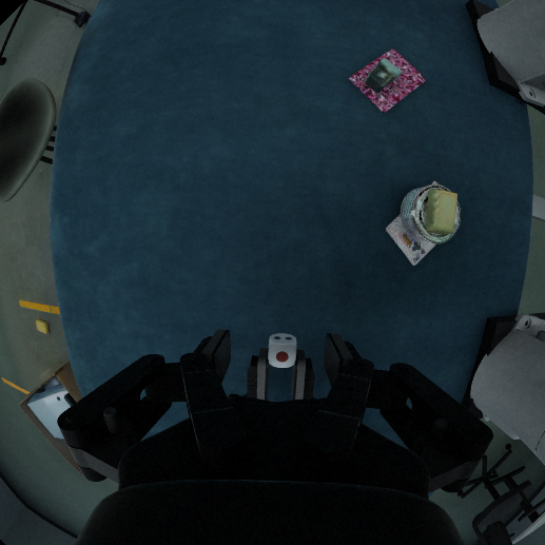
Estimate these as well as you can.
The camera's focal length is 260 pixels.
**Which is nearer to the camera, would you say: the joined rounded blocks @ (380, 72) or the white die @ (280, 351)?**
That would be the white die.

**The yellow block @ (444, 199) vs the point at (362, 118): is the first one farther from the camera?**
No

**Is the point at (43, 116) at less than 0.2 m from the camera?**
No

